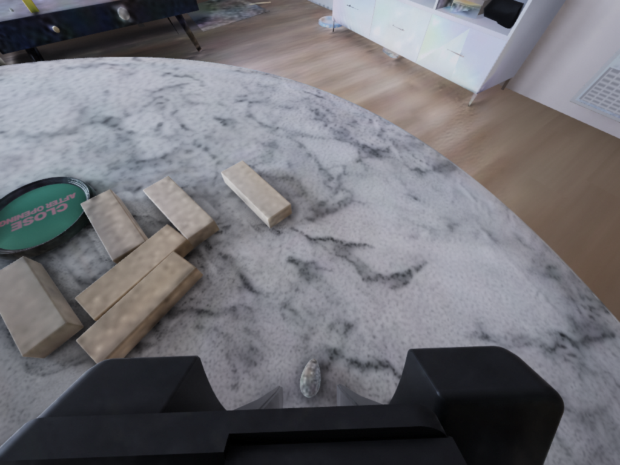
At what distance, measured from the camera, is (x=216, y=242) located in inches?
7.89

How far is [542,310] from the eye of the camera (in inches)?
6.83

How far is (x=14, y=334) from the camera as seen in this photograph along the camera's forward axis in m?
0.146

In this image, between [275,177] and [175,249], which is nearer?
[175,249]

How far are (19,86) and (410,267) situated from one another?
560 millimetres

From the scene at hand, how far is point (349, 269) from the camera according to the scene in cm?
18.9

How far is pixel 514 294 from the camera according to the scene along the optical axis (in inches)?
7.07

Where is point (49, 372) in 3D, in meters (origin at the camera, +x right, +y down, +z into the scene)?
(-0.165, 0.089, 0.149)

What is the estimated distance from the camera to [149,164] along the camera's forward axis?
0.249 meters

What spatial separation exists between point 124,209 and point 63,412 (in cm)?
21.0

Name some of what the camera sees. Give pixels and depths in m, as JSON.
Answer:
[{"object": "wooden block", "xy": [111, 211], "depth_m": 0.198}]

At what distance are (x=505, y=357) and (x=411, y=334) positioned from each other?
13.6 centimetres

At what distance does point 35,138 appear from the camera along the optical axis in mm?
270

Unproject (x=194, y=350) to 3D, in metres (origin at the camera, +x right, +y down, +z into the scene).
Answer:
(-0.077, 0.079, 0.156)

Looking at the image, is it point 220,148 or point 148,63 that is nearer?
point 220,148

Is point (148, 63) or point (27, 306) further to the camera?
point (148, 63)

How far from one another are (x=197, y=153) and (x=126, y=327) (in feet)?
0.609

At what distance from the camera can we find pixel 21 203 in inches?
8.42
